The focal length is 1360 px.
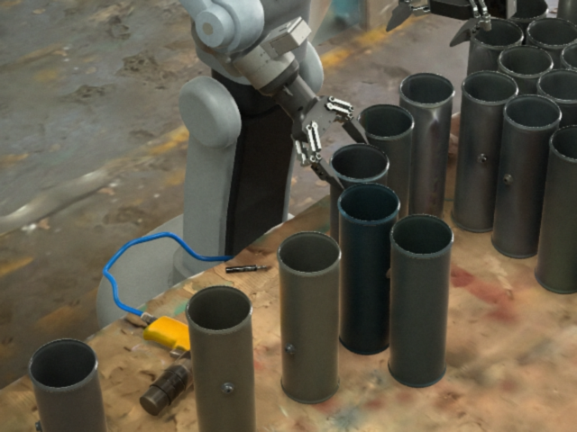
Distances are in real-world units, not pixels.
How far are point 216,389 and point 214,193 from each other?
940mm

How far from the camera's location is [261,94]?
2.55 metres

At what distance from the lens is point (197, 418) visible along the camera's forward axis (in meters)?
1.91

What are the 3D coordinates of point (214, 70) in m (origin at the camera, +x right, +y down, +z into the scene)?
(-0.142, -0.278, 2.585)

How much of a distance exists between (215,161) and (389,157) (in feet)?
2.16

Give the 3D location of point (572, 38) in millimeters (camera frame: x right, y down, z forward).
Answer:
(477, -299, 2274)

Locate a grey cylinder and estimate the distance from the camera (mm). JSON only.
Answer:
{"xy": [316, 283], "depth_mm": 1842}

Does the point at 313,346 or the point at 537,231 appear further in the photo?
the point at 537,231

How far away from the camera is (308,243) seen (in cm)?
190.6

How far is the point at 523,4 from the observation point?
7.728 ft

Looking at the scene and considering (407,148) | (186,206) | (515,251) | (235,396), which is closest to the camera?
(235,396)

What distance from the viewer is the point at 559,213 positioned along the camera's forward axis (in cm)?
207.2

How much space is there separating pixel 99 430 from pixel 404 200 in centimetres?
65.1

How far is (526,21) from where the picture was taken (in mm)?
2279

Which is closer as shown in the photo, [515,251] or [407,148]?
[407,148]

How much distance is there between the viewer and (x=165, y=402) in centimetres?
198.4

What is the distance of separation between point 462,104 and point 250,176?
26.13 inches

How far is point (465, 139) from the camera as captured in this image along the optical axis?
2.17m
